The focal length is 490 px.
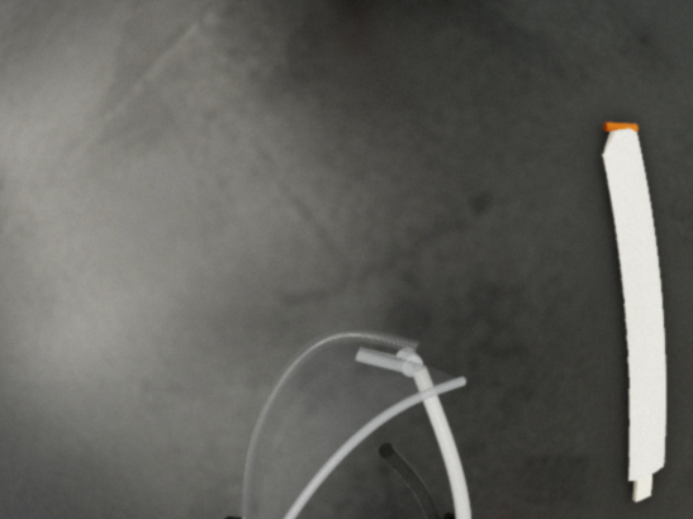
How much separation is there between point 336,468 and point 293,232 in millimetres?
114

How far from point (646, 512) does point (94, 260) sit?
333 mm

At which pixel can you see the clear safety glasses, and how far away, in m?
(322, 409), 0.115 m

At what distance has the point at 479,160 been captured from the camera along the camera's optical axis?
0.711 ft

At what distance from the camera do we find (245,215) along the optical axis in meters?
0.215

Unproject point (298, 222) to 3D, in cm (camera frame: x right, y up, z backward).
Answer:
(-2.1, 1.6, -21.6)

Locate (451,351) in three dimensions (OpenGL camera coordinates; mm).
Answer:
(48, -43, -220)

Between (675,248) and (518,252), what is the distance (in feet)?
0.314

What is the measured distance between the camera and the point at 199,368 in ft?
0.712

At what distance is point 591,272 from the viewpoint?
0.724 ft

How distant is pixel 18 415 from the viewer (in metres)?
0.216

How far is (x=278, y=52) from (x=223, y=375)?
15.2 centimetres

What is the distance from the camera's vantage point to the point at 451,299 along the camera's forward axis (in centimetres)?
21.9

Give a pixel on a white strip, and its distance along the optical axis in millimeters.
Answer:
[654,398], 219 millimeters

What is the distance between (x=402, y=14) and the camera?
0.699 ft

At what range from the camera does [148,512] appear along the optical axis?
0.220 metres
